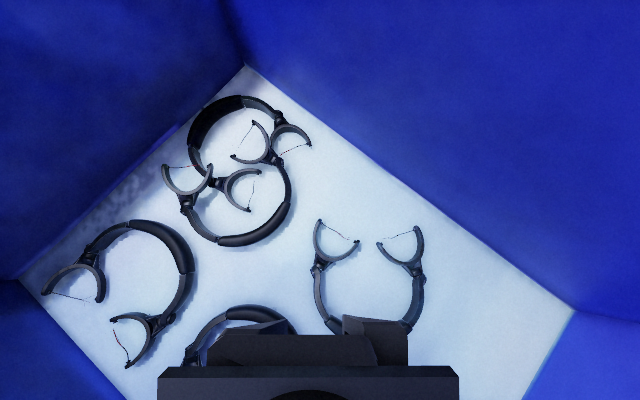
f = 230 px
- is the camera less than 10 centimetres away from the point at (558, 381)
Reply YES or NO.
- NO.
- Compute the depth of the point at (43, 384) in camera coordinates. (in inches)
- About 10.5 inches.
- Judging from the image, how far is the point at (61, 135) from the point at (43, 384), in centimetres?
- About 28.8 centimetres.
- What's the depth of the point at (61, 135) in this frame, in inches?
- About 10.9 inches.
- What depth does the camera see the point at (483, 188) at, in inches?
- About 10.2 inches.
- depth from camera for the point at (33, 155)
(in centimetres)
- About 27.1 centimetres.
